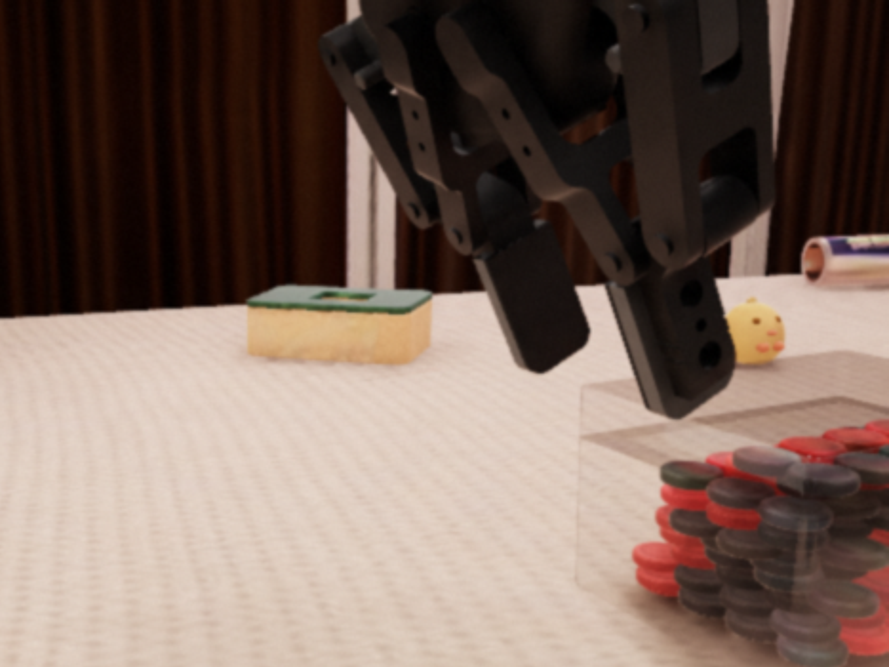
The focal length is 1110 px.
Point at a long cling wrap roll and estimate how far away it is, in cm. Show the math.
Pixel: (869, 256)
Edge pixels: (845, 236), (845, 285)
Size in pixels = 285 - 236 = 49 px
True size: about 3.9 cm
Distance from the camera = focal length * true size / size in pixels = 1110 * 3.9 / 49 = 88.3 cm
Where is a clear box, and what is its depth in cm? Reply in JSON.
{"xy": [632, 517], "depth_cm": 32.1}
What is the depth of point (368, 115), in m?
0.302
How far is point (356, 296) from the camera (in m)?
0.710
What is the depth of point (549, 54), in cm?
22.2
